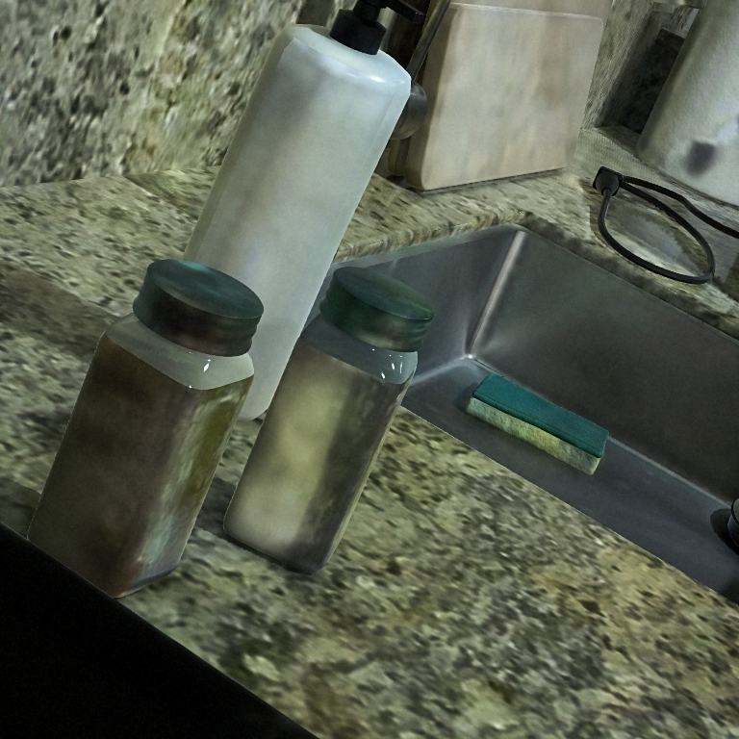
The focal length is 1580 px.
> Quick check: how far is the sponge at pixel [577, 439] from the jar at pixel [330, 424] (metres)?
0.645
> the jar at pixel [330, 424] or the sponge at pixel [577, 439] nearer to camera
jar
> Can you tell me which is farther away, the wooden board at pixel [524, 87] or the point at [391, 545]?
wooden board at pixel [524, 87]
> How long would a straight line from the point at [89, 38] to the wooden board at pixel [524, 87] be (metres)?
0.570
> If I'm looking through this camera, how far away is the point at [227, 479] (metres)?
0.693
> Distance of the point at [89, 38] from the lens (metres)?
0.916
